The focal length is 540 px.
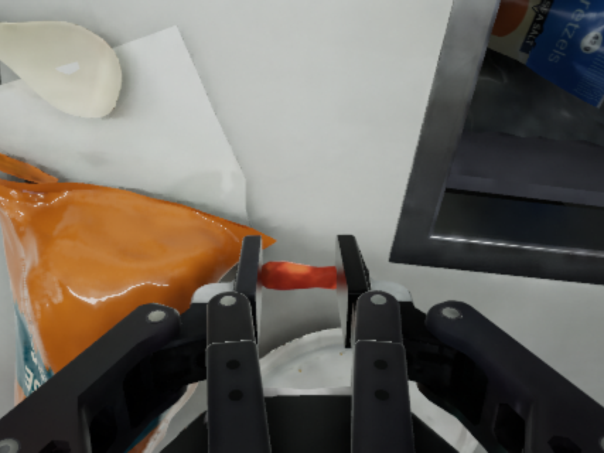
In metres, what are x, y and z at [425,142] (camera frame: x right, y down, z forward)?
(0.054, -0.037, 0.240)

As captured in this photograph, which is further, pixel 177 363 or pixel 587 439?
pixel 177 363

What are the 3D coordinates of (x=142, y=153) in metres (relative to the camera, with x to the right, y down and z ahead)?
(-0.072, -0.033, 0.241)

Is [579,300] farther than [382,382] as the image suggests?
Yes

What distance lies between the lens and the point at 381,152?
0.24 meters

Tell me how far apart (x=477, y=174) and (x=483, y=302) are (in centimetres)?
27.8

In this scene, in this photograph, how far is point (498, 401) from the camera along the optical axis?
0.13 meters

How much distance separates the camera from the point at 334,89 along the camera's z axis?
230mm

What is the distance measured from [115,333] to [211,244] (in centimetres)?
8.3

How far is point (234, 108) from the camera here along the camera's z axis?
0.23 meters

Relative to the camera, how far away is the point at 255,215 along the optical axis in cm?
25.9

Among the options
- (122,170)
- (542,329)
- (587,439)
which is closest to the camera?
(587,439)

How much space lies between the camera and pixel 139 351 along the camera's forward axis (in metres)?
0.13

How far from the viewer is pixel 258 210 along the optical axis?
258 mm

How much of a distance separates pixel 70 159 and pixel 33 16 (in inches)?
2.37

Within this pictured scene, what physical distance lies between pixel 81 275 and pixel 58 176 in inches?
2.68

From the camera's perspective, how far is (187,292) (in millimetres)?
207

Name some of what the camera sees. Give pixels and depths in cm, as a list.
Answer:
- beige spoon (78, 95): 22.4 cm
